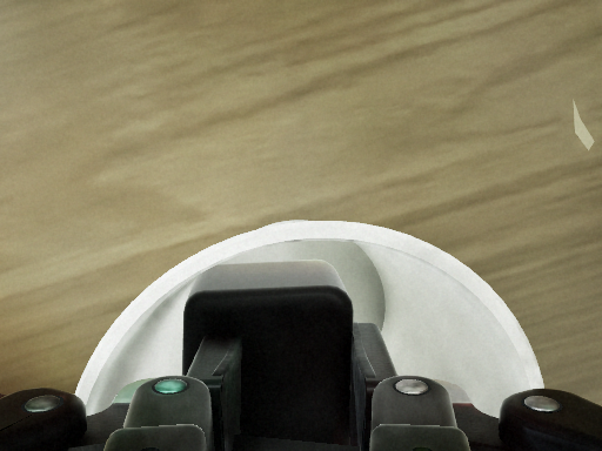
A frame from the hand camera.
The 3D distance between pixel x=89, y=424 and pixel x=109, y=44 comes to 14.9 cm.
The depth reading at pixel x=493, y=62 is 22.8 cm.
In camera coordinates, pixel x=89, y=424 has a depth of 11.1 cm.
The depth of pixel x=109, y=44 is 22.8 cm.
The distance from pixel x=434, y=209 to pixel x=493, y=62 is 5.0 cm.
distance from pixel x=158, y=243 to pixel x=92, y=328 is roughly 3.7 cm
